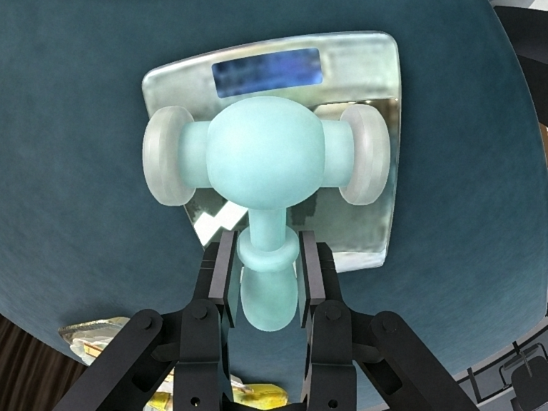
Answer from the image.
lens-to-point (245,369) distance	301 mm
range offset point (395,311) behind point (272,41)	132 mm
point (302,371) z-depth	307 mm
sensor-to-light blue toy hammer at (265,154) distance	67 mm
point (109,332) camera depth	254 mm
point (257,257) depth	102 mm
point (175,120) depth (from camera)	72 mm
